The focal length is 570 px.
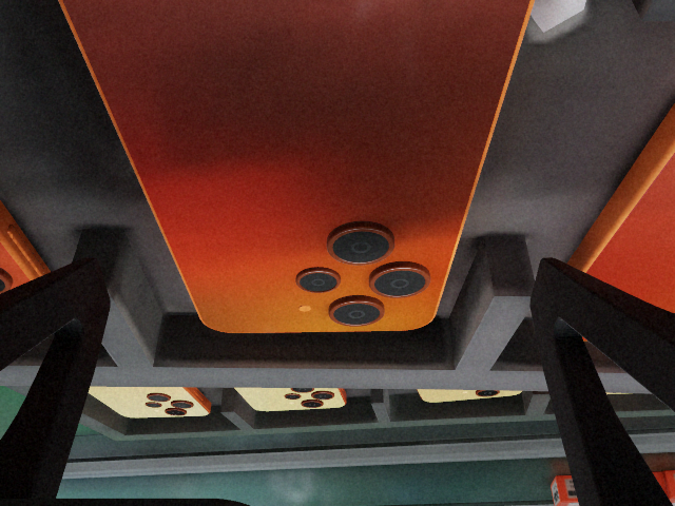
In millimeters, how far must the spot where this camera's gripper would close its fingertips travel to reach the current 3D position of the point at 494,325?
63

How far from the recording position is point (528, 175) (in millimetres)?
142

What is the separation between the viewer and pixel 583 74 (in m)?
0.116

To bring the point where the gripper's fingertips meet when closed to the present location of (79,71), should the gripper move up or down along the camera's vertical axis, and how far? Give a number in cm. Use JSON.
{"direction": "up", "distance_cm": 4.4}

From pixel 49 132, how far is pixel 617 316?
0.124m

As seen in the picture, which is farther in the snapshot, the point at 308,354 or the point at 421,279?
the point at 308,354

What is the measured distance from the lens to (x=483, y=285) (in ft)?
0.533

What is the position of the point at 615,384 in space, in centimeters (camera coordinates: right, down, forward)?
(10.0, 4.7, 20.4)

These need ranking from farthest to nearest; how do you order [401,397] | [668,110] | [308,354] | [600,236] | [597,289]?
[401,397] → [308,354] → [600,236] → [668,110] → [597,289]

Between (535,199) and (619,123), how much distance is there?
0.095 feet

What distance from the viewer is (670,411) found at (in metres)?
0.428

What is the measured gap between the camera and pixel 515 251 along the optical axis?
0.528ft

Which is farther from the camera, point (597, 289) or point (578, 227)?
point (578, 227)

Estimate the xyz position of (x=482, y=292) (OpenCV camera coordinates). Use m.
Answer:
(0.042, 0.011, 0.164)

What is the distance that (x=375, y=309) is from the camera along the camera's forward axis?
0.177m

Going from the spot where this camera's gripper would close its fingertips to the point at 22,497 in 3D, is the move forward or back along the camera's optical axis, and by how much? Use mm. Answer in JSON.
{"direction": "back", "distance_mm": 29}

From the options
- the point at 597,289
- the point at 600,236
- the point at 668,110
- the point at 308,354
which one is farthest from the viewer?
the point at 308,354

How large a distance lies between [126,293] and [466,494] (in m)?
1.087

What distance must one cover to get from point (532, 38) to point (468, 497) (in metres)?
1.157

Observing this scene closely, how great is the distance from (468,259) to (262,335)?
0.252ft

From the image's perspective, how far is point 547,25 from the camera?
106mm

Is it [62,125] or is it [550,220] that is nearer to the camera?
[62,125]

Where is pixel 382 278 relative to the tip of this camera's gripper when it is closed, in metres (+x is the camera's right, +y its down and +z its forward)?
(0.017, 0.001, 0.031)

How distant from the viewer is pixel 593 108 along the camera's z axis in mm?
124

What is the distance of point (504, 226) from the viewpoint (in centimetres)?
16.0

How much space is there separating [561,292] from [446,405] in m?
0.360

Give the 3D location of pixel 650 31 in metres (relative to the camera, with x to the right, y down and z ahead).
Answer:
(0.060, -0.043, 0.108)
